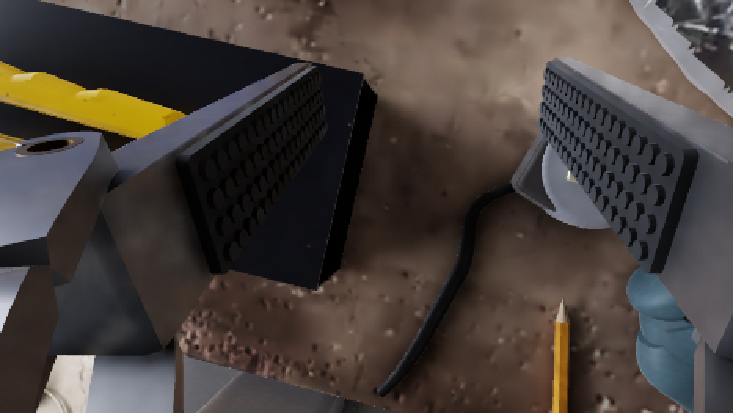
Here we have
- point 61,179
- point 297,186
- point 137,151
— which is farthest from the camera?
point 297,186

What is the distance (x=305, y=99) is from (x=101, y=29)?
137mm

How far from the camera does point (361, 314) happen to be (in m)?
0.225

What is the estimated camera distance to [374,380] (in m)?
0.225

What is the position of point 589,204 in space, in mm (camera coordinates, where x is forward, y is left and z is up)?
(176, -104, 1)

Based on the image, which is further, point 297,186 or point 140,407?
point 297,186

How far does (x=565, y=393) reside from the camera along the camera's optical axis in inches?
7.86

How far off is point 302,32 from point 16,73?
0.384 ft

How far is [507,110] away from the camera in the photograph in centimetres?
20.5

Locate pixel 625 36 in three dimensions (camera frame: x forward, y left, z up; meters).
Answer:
(0.192, -0.133, 0.086)

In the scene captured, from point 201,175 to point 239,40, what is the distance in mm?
191

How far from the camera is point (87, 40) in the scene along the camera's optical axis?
0.197 metres

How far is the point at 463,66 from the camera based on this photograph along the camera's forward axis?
0.208 metres

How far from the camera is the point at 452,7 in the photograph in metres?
0.207

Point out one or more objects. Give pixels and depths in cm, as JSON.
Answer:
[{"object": "black strap", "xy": [441, 305], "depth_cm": 21.2}]

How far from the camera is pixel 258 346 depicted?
9.31 inches

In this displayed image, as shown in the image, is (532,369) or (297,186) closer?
(297,186)
